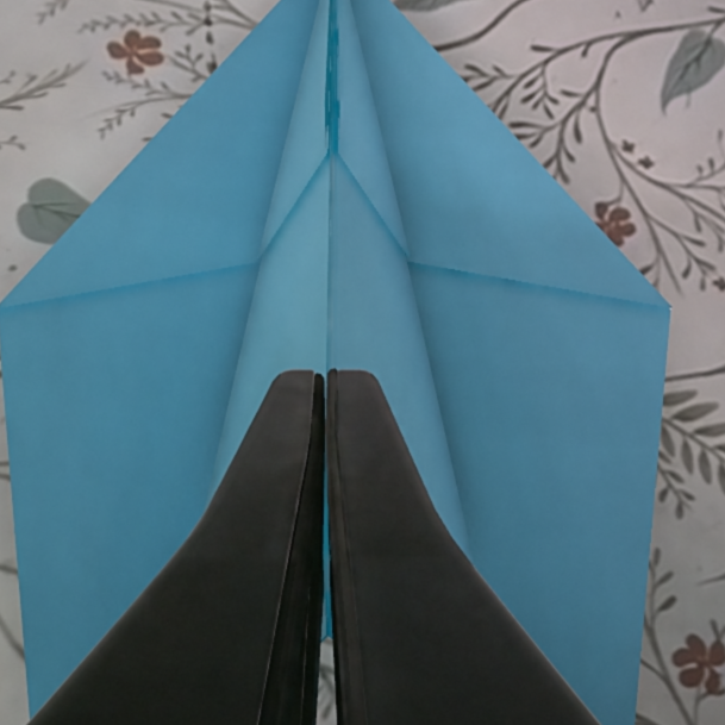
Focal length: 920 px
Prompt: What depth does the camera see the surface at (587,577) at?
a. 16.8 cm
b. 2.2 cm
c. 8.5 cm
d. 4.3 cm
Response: a

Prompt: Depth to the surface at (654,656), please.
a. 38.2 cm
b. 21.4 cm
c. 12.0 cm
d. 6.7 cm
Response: b

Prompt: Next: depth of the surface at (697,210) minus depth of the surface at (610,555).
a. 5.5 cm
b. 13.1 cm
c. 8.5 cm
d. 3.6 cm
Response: c

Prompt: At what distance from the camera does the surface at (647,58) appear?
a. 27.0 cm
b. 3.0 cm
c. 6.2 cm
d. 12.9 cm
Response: a

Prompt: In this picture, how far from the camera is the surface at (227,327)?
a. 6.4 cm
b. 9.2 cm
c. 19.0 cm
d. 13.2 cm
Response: c

